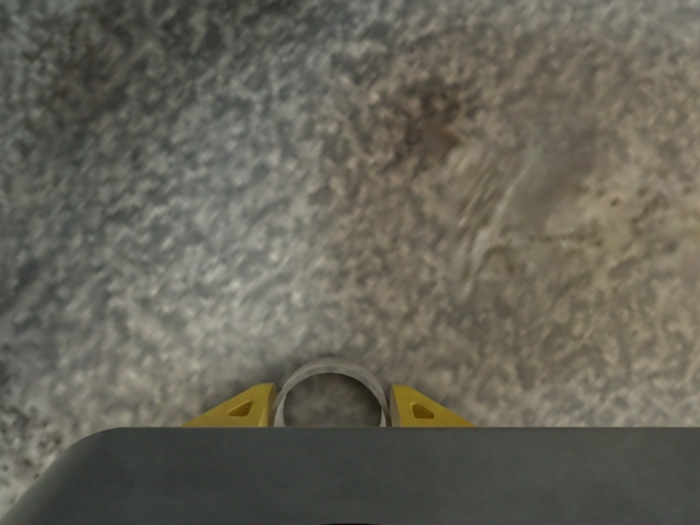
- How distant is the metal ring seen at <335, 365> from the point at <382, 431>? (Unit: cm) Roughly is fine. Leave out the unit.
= 9
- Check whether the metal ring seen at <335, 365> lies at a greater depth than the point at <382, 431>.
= yes
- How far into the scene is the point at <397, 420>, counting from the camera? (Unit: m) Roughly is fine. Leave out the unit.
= 0.11
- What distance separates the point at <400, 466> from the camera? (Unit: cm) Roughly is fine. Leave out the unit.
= 2
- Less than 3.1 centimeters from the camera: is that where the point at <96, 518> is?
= yes
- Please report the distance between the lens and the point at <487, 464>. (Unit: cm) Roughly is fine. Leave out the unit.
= 2
